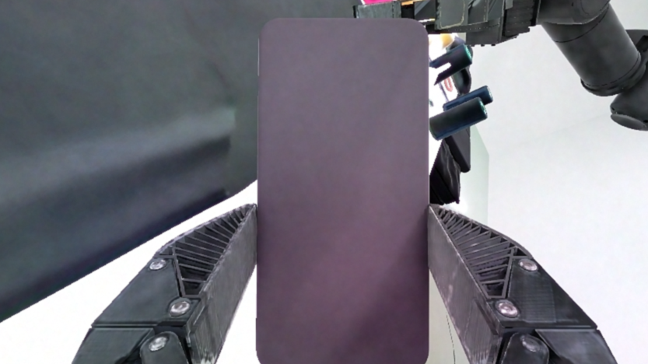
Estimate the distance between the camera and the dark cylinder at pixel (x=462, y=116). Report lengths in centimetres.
65.0 cm
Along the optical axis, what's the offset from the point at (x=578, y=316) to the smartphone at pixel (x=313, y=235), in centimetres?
6.5 cm
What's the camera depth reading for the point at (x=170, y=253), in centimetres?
11.3 cm
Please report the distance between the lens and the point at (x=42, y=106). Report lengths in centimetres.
17.2 cm
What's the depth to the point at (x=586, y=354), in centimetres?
6.7 cm
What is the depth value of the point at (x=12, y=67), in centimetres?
16.9 cm
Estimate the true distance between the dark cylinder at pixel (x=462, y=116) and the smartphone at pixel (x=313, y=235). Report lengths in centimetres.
60.8 cm
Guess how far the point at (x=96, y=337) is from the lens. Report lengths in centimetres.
7.7 cm
